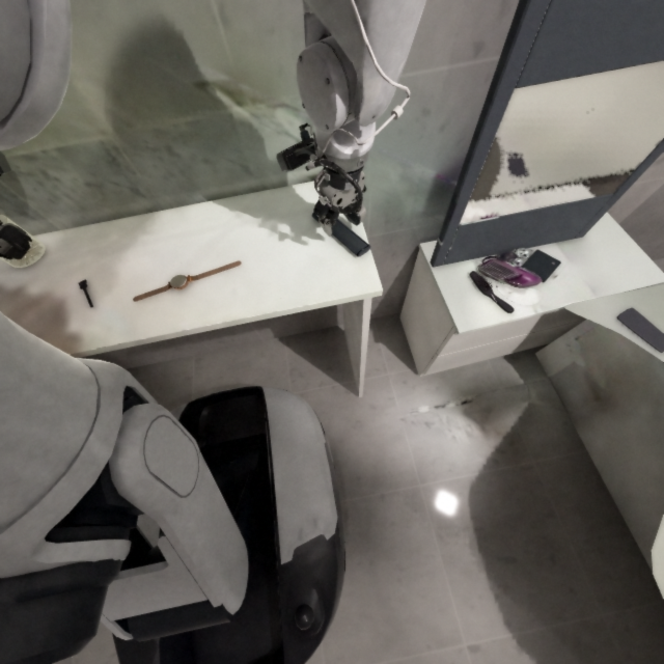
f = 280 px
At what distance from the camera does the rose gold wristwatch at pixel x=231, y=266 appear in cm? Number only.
55.6
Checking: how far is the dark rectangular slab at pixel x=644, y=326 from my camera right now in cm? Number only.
73.1
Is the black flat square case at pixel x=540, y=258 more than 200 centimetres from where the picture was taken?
No.
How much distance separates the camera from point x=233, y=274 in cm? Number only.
54.9
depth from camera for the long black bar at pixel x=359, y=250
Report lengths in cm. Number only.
53.3
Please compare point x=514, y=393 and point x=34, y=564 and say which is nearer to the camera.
point x=34, y=564
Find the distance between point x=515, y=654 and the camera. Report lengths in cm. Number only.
86.8
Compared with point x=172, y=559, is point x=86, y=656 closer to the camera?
No.
